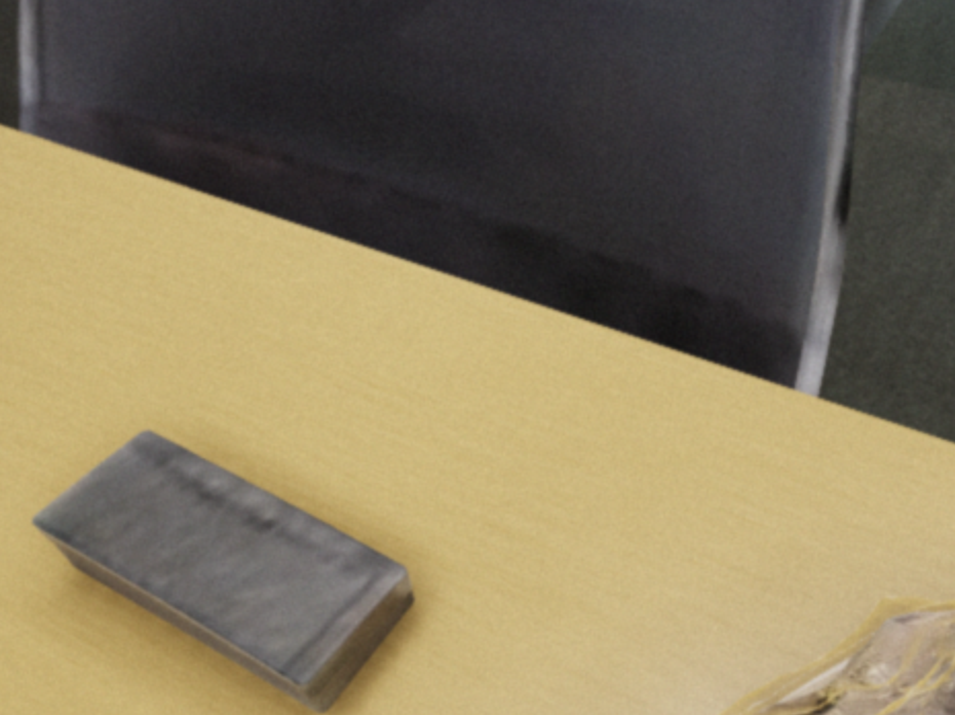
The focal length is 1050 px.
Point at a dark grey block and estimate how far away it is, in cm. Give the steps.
Position in the image: (173, 500)
Endpoints: (86, 474), (376, 649)
Size in pixels = √((376 − 86)² + (649 − 474)²) = 339 px
Actual size ≈ 11.9 cm
Distance from the camera = focal length × actual size ÷ size in pixels = 1050 × 11.9 ÷ 339 = 36.9 cm
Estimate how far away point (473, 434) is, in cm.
41.0
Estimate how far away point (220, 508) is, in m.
0.354
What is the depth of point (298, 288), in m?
0.475
